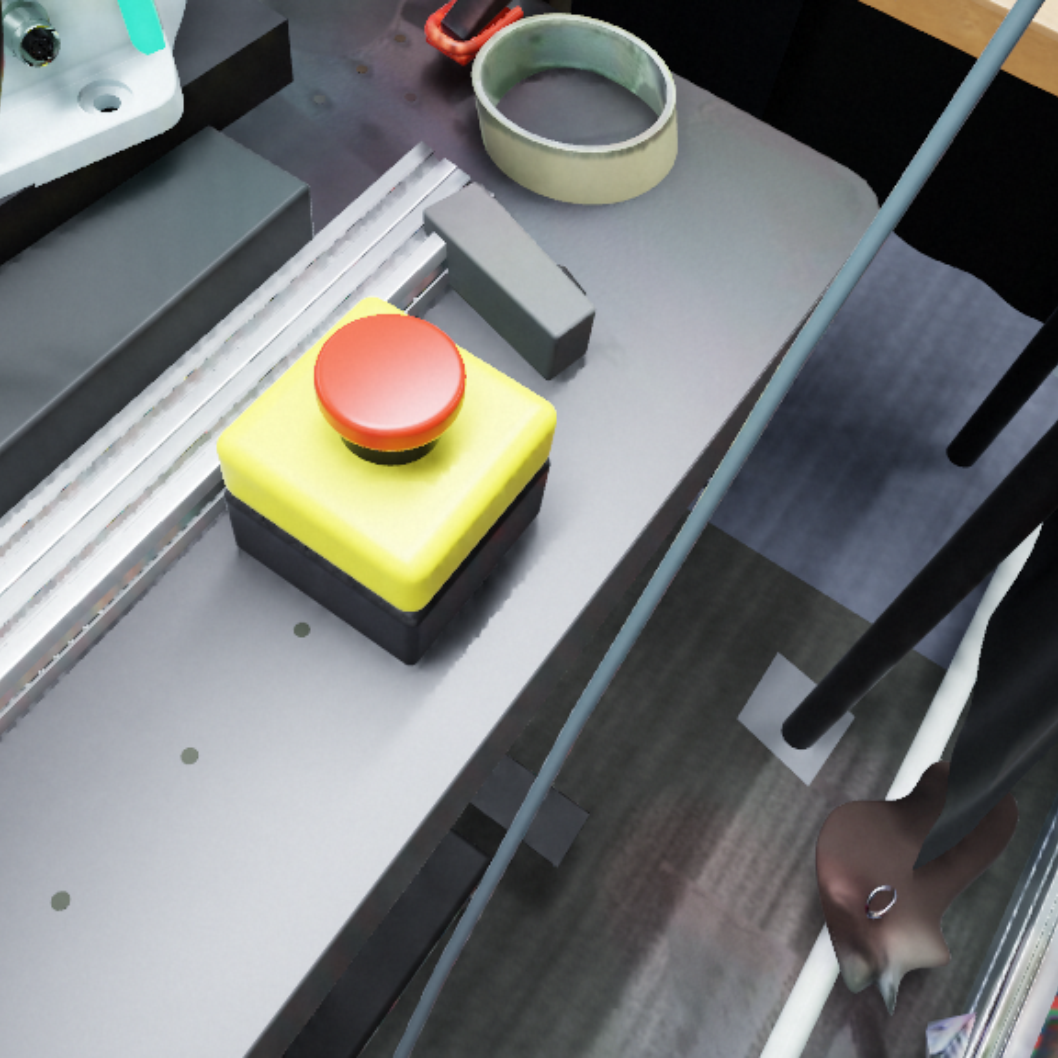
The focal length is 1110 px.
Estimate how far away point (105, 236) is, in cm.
35.7
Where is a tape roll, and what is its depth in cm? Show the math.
Pixel: (603, 50)
Edges: (478, 108), (675, 108)
Size in pixels = 675 - 478 = 197 px
Real size ≈ 7.9 cm
Distance from the camera = focal length · real size / size in pixels = 1110 · 7.9 / 197 = 44.5 cm
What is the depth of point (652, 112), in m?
0.47
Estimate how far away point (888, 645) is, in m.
0.99
